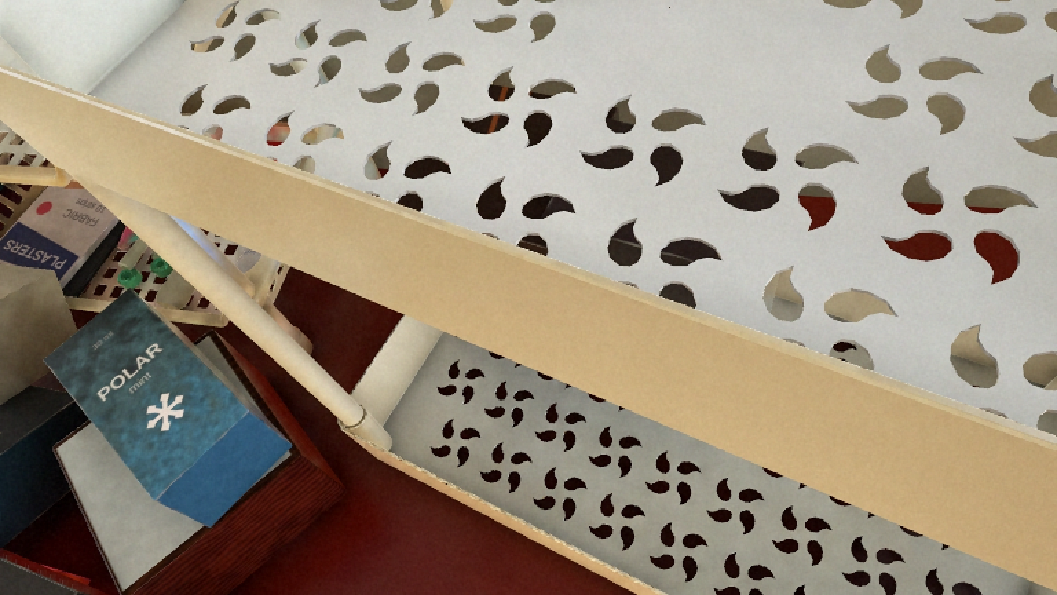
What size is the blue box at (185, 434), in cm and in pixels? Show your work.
Actual size ≈ 12.4 cm
Edges: (81, 327), (244, 494)
Size in pixels = √((244 - 81)² + (494 - 327)²) = 233 px
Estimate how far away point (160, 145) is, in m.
0.15
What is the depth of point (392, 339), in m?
0.42
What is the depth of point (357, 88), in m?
0.20
